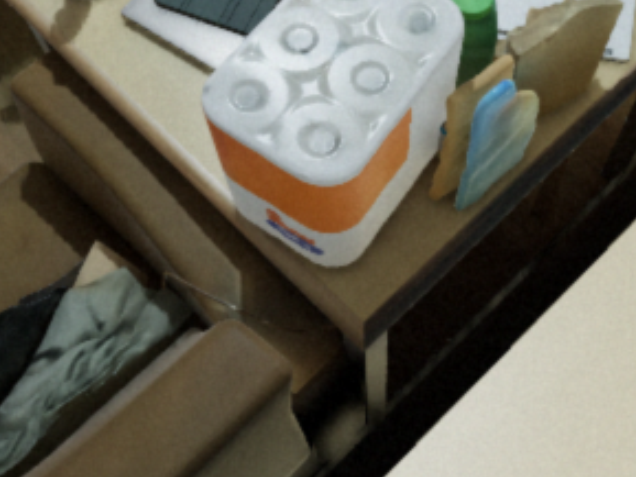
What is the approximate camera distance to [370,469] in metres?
1.99

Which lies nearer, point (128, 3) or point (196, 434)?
point (196, 434)

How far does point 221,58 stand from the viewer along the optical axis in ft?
4.83

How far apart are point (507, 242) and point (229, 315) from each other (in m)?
0.94

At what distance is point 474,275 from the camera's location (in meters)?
2.14

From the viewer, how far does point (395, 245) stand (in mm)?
1355

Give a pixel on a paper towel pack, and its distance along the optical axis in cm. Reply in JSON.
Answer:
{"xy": [333, 126], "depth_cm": 110.0}

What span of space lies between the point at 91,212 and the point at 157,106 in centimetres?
38.4

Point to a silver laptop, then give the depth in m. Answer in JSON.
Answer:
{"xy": [188, 36], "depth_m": 1.493}

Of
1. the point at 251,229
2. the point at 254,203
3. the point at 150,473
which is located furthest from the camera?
the point at 251,229

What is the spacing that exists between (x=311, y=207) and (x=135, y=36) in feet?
1.82

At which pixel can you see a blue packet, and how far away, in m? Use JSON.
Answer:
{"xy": [509, 115], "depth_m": 1.216}

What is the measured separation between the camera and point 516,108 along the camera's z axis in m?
1.22

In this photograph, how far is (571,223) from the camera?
2.08 meters

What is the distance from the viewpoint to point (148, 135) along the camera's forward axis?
1457 mm

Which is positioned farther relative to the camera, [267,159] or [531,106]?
[531,106]

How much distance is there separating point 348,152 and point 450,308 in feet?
3.58

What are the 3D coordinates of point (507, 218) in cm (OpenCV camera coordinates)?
(44.2, -4.7, 218.9)

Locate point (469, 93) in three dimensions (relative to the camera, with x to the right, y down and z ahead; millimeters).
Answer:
(196, -187, 1201)

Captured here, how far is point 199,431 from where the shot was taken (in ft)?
3.93
